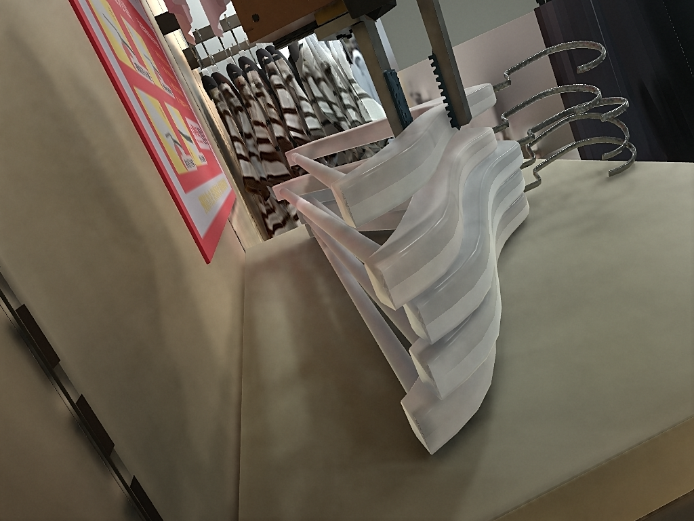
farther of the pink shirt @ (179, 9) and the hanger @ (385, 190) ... pink shirt
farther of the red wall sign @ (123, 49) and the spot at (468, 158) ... red wall sign @ (123, 49)
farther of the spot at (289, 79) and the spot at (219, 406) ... spot at (289, 79)
